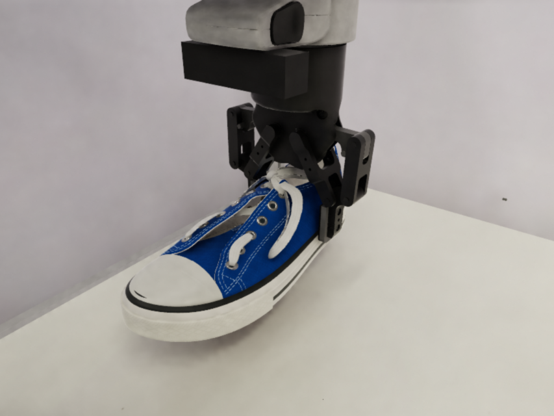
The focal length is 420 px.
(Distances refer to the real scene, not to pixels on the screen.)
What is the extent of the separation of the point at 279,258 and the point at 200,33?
170 mm

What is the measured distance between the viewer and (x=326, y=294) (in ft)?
1.333

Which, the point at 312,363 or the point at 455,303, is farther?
the point at 455,303

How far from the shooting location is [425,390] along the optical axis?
1.013ft

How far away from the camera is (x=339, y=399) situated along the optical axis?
11.92 inches

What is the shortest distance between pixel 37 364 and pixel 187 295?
0.480ft

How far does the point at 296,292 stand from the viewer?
0.409m

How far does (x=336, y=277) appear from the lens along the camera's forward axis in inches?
16.93

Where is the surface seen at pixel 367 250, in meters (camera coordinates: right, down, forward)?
(0.102, 0.048, 0.474)

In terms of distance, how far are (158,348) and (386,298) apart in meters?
0.210

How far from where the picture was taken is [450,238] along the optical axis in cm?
49.8

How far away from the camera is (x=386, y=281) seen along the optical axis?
0.424m

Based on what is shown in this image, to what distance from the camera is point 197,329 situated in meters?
0.281

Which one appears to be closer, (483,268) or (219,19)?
(219,19)

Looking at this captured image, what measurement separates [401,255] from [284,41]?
290 mm

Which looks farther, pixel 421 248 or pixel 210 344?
pixel 421 248

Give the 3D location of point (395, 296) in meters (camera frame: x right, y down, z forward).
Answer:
(0.115, 0.085, 0.404)
